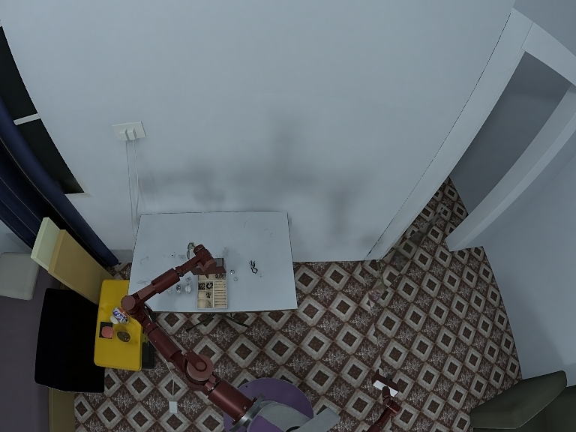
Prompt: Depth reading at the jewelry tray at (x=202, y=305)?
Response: 1.29 m

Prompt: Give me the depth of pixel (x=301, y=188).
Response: 1.51 m

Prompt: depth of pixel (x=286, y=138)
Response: 1.20 m

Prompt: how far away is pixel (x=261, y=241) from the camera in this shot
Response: 1.54 m

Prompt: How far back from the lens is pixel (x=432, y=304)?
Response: 2.18 m

